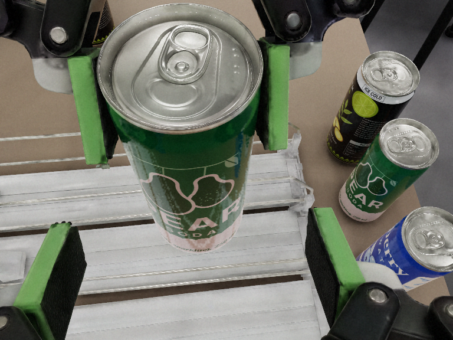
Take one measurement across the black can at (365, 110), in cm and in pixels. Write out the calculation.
Actual size ≈ 13.4 cm
Edges: (333, 155), (404, 56)
Size in the image = √((404 - 333)² + (155 - 56)²) = 122 px
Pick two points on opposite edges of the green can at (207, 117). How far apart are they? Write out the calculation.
Actual size ≈ 4.9 cm
Edges: (125, 152), (260, 96)
Size in the image = √((260 - 125)² + (152 - 96)²) = 146 px
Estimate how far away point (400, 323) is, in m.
0.105
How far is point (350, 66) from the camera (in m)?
0.553
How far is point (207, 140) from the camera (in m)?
0.119
